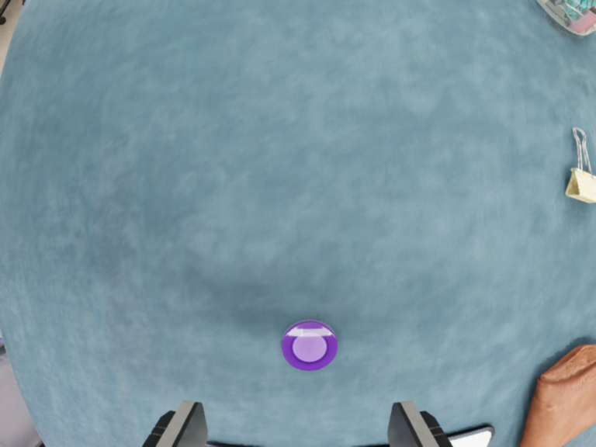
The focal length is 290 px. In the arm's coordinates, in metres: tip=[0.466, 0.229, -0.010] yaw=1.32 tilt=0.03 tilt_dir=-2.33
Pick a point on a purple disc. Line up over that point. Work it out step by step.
Purple disc: at (313, 335)
Going straight down, the gripper lands at: (299, 362)
Error right in the image ≈ 0.007 m
Error up in the image ≈ 0.016 m
Image right, in the arm's axes = (cos(yaw), sin(yaw)) = (cos(1.32), sin(1.32)) = (0.248, 0.969)
Image up, in the arm's axes = (-sin(yaw), cos(yaw)) = (-0.969, 0.248)
Move = error right × image right + error up × image up = 0.007 × (0.248, 0.969) + 0.016 × (-0.969, 0.248) = (-0.014, 0.011) m
Target = tip + move = (0.466, 0.229) + (-0.014, 0.011) = (0.452, 0.240) m
Length of the move = √((-0.014)² + 0.011²) = 0.018 m
Lined up already (within 0.02 m)? 0.018 < 0.02, so yes
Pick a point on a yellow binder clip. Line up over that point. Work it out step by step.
Yellow binder clip: at (586, 192)
Going straight down, the gripper lands at: (299, 362)
Error right in the image ≈ 0.195 m
Error up in the image ≈ 0.097 m
Image right, in the arm's axes = (cos(yaw), sin(yaw)) = (cos(1.32), sin(1.32)) = (0.248, 0.969)
Image up, in the arm's axes = (-sin(yaw), cos(yaw)) = (-0.969, 0.248)
Move = error right × image right + error up × image up = 0.195 × (0.248, 0.969) + 0.097 × (-0.969, 0.248) = (-0.046, 0.213) m
Target = tip + move = (0.466, 0.229) + (-0.046, 0.213) = (0.420, 0.442) m
Length of the move = √((-0.046)² + 0.213²) = 0.218 m
Lined up already (within 0.02 m)? 0.218 ≥ 0.02, so no
